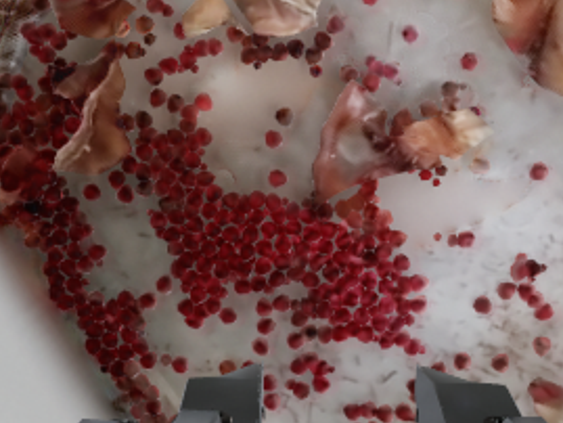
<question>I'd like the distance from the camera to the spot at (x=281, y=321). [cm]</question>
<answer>31.2 centimeters</answer>
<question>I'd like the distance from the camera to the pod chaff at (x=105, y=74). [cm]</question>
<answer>30.1 centimeters</answer>
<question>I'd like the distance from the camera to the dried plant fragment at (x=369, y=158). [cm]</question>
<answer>29.8 centimeters</answer>
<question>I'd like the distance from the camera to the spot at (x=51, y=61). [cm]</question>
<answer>30.5 centimeters</answer>
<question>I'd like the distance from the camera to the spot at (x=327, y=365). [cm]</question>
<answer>31.1 centimeters</answer>
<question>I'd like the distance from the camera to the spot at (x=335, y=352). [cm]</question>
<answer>31.2 centimeters</answer>
